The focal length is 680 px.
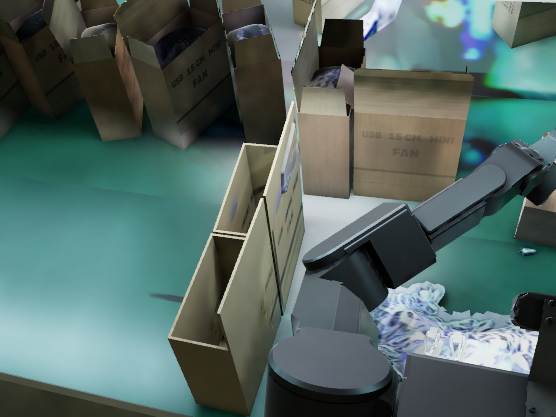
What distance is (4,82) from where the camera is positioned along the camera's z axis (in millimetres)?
1638

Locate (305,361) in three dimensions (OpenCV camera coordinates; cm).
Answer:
(2.6, 14.7, 64.7)

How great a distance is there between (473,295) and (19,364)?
0.865 metres

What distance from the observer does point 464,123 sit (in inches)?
49.05

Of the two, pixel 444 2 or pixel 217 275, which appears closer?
pixel 217 275

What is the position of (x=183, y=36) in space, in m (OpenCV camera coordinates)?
(-0.205, -0.366, 1.486)

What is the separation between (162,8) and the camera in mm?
1485

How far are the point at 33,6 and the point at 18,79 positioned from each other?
180 millimetres

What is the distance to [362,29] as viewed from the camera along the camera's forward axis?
4.532 ft

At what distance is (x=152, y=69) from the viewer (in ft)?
4.705

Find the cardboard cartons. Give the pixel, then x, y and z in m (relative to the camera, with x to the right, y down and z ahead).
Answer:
(280, 192), at (0.003, -0.025, 1.116)

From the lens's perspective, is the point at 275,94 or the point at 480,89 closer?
the point at 275,94

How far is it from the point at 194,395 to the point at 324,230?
0.445 m

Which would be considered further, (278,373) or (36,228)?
(36,228)

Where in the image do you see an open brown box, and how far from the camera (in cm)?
[426, 128], 127.2 cm

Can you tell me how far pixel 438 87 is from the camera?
118.8 centimetres

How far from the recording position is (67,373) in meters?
1.231

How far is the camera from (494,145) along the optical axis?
4.945 feet

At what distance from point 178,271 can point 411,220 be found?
21.50 inches
